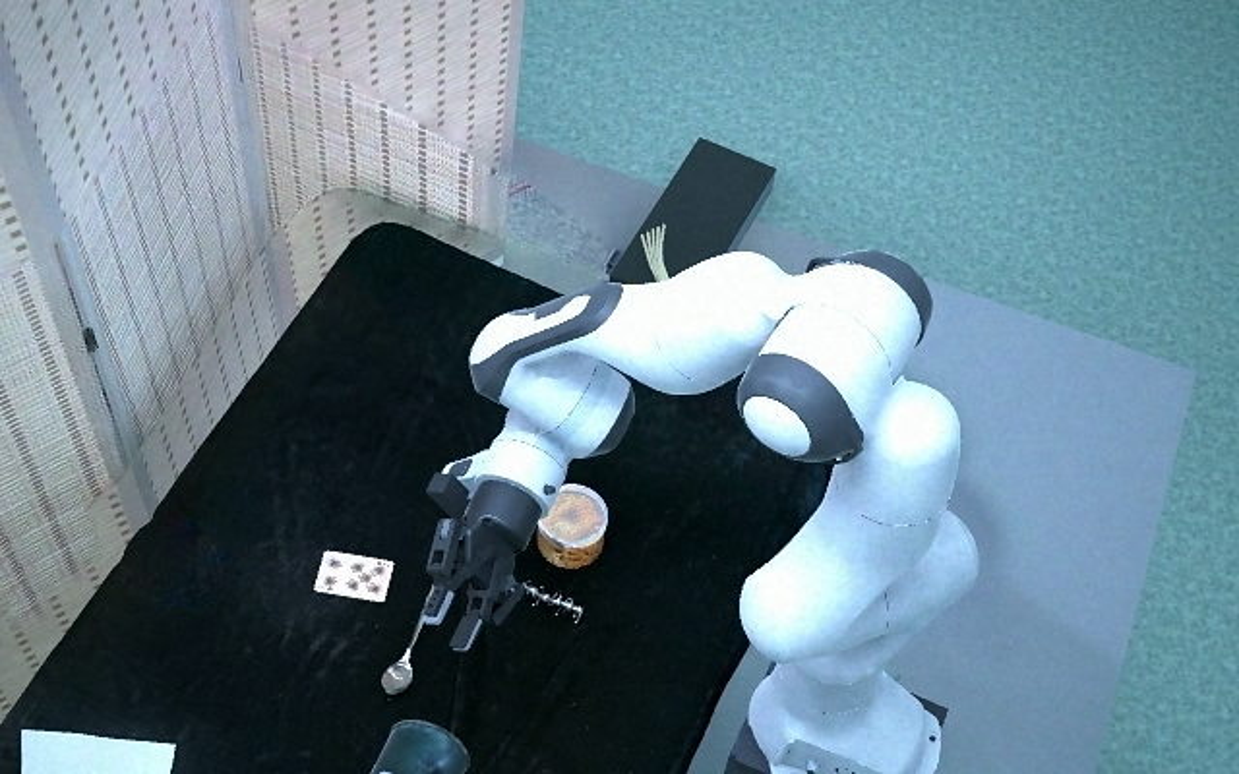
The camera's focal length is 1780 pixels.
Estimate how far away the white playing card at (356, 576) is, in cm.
216.1
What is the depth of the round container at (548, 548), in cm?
221.8
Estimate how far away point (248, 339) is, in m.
2.83
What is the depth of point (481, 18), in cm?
278.8
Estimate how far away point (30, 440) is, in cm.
226.7
